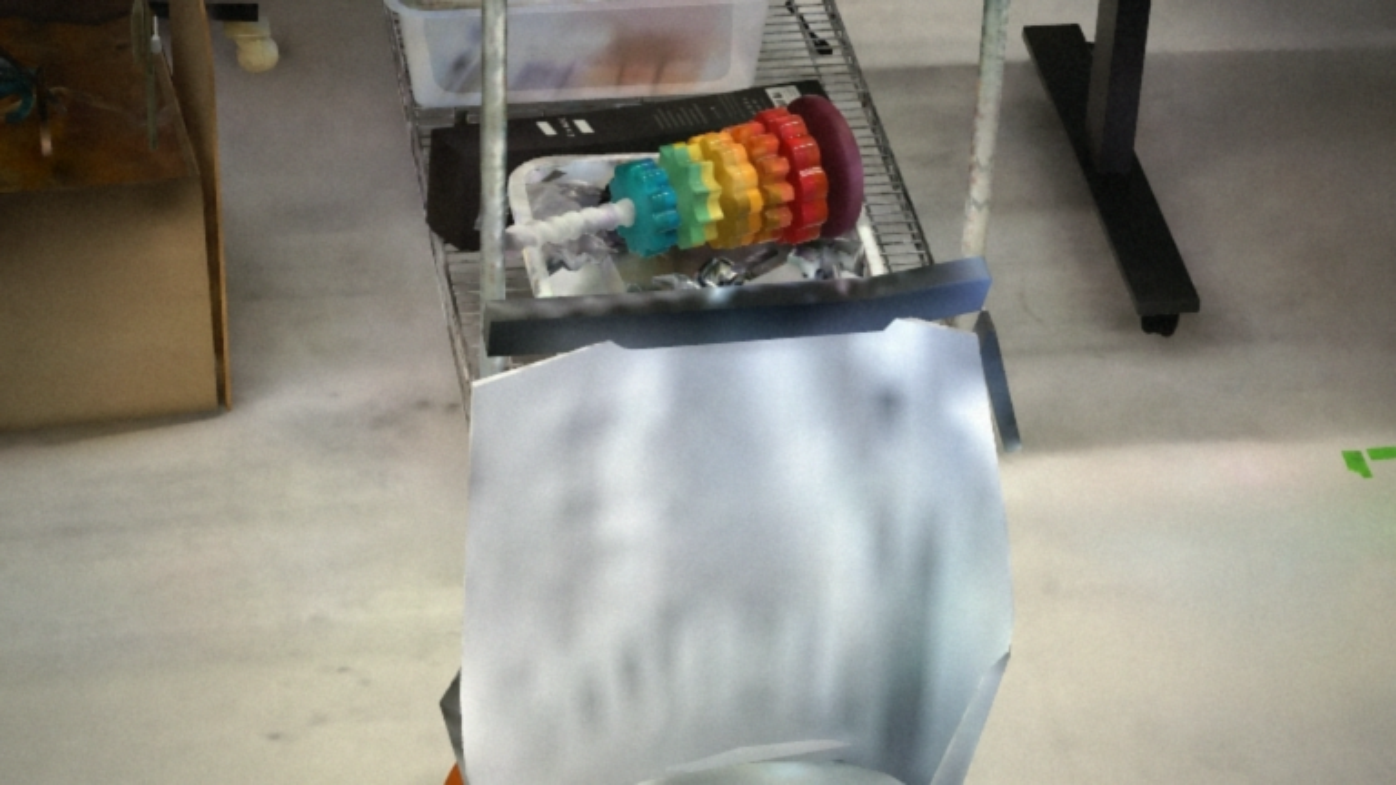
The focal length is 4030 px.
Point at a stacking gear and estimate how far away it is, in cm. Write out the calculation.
Pixel: (642, 175)
Edges: (632, 162), (657, 254)
Apparent size = sqrt((657 - 632)^2 + (254 - 162)^2) = 95 px
Physical size ≈ 10.0 cm
Depth = focal length * physical size / apparent size = 4030 * 10.0 / 95 = 424.2 cm
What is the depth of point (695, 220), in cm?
414.1
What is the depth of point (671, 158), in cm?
415.8
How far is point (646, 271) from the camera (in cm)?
420.3
